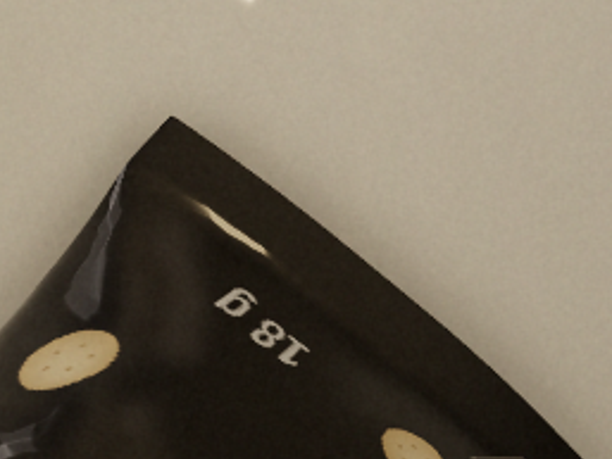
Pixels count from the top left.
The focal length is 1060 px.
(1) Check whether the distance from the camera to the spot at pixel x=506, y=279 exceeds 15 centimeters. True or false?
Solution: True
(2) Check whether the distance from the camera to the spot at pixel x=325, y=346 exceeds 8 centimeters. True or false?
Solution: True
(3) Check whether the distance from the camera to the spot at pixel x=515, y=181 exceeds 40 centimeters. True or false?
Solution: False
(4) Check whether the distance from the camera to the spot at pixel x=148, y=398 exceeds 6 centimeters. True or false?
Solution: True
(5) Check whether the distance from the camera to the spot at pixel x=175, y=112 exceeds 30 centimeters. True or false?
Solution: False
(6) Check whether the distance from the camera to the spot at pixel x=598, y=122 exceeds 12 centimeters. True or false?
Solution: True
